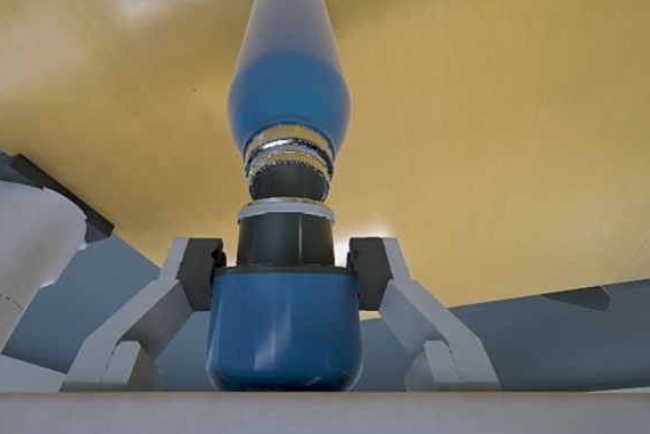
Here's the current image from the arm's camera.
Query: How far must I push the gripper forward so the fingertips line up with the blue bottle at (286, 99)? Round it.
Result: 2 inches.
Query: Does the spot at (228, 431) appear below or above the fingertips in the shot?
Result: Below.
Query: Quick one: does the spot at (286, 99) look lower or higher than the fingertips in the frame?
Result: Higher.
